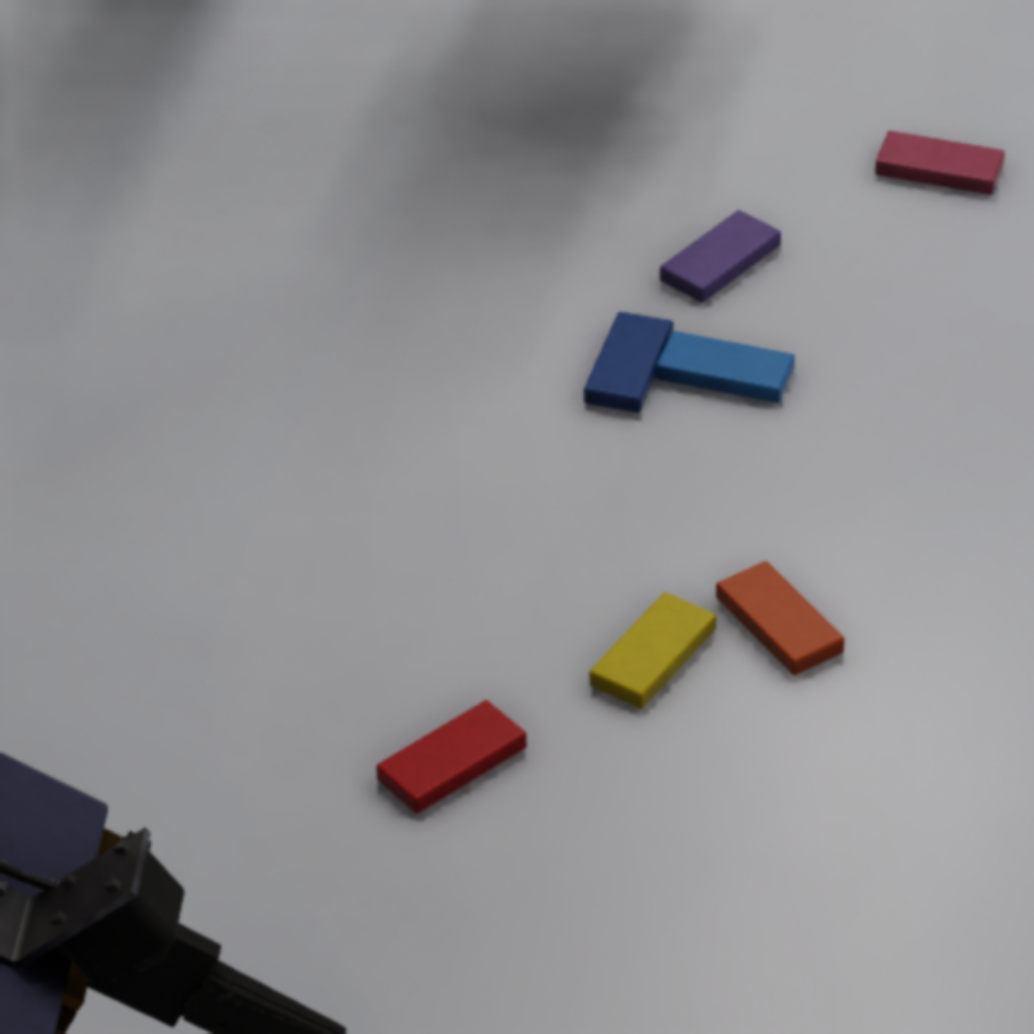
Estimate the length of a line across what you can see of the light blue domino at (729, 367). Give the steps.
True span ≈ 4.4 cm
Endpoints: (661, 354), (789, 379)
Apparent span = √((789 − 661)² + (379 − 354)²) = 130 px
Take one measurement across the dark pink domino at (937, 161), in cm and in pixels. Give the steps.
True span ≈ 4.3 cm
Endpoints: (879, 152), (999, 172)
Apparent span = √((999 − 879)² + (172 − 152)²) = 122 px
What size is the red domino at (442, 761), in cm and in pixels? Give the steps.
True span ≈ 4.4 cm
Endpoints: (391, 792), (511, 720)
Apparent span = √((511 − 391)² + (792 − 720)²) = 140 px
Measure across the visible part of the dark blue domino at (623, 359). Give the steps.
True span ≈ 2.0 cm
Endpoints: (601, 351), (655, 372)
Apparent span = √((655 − 601)² + (372 − 351)²) = 58 px
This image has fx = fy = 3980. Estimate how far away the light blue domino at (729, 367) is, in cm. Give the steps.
Depth = focal length × true span / apparent span = 3980 × 4.4 / 130 = 134.7 cm
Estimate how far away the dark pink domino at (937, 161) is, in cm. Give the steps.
Depth = focal length × true span / apparent span = 3980 × 4.3 / 122 = 140.3 cm
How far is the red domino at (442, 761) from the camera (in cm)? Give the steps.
Depth = focal length × true span / apparent span = 3980 × 4.4 / 140 = 125.1 cm
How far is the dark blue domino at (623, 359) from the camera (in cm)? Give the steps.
Depth = focal length × true span / apparent span = 3980 × 2.0 / 58 = 137.2 cm
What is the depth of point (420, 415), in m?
1.312
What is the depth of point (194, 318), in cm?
134.9
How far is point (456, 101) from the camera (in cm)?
144.3
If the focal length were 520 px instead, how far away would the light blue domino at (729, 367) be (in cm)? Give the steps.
Depth = focal length × true span / apparent span = 520 × 4.4 / 130 = 17.6 cm
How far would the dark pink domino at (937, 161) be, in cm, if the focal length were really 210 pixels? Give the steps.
Depth = focal length × true span / apparent span = 210 × 4.3 / 122 = 7.4 cm
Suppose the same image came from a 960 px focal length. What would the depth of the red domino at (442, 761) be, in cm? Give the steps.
Depth = focal length × true span / apparent span = 960 × 4.4 / 140 = 30.2 cm
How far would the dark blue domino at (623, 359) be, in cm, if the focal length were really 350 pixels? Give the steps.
Depth = focal length × true span / apparent span = 350 × 2.0 / 58 = 12.1 cm
